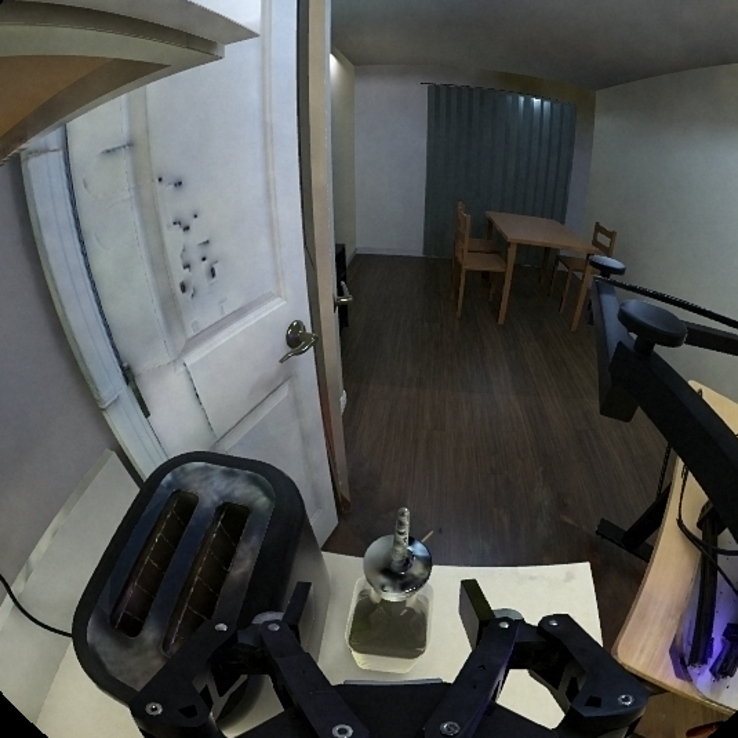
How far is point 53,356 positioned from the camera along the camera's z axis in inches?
11.66

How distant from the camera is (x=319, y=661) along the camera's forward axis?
11.09 inches

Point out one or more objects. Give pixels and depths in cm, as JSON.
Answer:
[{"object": "olive oil bottle", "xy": [375, 621], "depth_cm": 17.0}]

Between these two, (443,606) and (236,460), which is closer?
(236,460)

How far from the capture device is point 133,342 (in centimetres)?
42.3

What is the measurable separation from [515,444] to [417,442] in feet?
1.71

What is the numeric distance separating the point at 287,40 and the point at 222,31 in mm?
605

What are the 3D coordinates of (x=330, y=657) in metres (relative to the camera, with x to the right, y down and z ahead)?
(-0.043, 0.308, 0.286)

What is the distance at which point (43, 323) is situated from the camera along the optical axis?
0.908 ft

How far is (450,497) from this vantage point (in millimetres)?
1476

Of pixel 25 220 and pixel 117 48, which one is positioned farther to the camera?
pixel 25 220

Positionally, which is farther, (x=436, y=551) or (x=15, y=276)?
(x=436, y=551)

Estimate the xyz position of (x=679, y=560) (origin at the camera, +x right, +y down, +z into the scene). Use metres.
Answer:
(0.538, 0.351, 0.381)

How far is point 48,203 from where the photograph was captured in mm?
235

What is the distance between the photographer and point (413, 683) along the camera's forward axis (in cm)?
7.7

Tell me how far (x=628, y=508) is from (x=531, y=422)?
2.430ft

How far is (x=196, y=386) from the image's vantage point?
0.56 meters

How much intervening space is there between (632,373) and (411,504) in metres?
1.43
